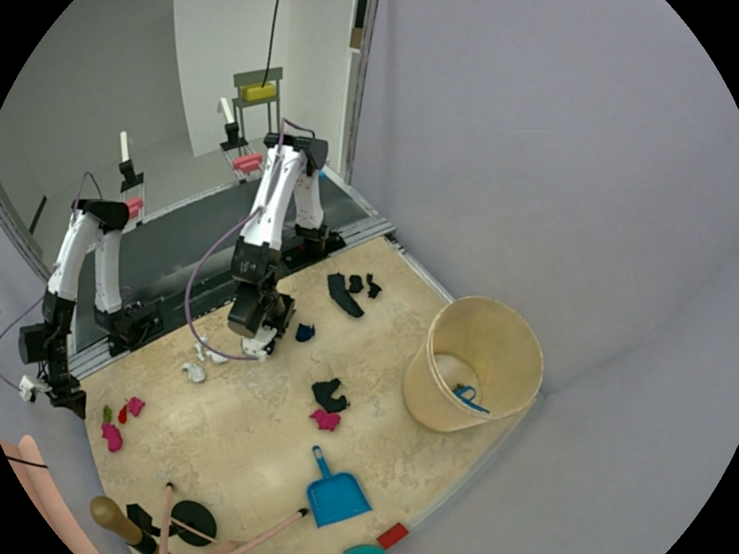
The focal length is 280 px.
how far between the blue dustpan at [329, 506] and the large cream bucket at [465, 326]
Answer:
about 491 millimetres
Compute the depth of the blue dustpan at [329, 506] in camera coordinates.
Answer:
about 435 millimetres
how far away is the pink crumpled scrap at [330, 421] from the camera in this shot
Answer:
about 540 millimetres
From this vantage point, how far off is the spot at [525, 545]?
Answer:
about 189 millimetres
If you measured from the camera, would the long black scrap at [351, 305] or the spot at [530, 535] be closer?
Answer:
the spot at [530, 535]
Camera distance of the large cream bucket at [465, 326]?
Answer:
about 590 millimetres
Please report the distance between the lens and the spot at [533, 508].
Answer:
about 254 millimetres
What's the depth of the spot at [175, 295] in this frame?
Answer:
about 675 millimetres
